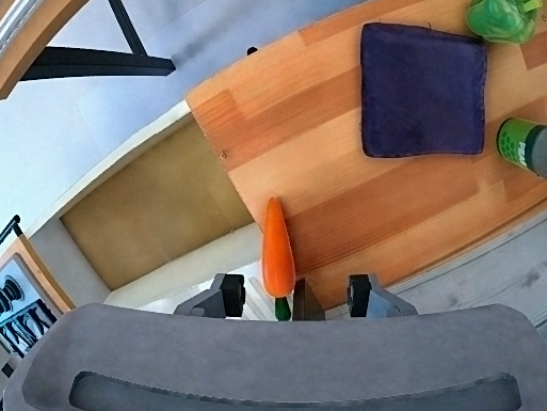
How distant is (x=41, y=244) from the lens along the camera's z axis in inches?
13.41

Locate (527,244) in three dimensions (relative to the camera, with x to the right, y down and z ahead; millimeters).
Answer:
(240, 39, 209)

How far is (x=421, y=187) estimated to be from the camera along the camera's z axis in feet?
0.769

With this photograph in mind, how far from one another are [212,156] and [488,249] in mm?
322

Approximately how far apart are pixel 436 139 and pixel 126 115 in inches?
32.06

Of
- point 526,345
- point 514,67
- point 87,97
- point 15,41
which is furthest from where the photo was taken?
point 87,97

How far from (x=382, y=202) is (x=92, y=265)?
1.433 ft

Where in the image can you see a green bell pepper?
(508, 9)

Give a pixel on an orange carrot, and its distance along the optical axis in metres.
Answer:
[273, 275], 0.247 metres

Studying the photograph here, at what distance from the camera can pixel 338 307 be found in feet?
0.945

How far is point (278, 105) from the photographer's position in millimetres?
221

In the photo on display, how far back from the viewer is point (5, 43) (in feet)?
0.650

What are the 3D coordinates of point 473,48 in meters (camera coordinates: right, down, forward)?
(0.158, -0.127, 0.176)

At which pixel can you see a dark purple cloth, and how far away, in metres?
(428, 116), 0.204 metres

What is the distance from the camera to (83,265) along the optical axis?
40.4 cm

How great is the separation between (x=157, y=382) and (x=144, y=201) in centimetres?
33.8

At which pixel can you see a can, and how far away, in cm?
[516, 137], 18.0 cm

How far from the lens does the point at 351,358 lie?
85mm

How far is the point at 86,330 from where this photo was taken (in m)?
0.094

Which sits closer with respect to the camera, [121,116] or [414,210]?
[414,210]

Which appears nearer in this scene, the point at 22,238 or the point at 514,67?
the point at 514,67
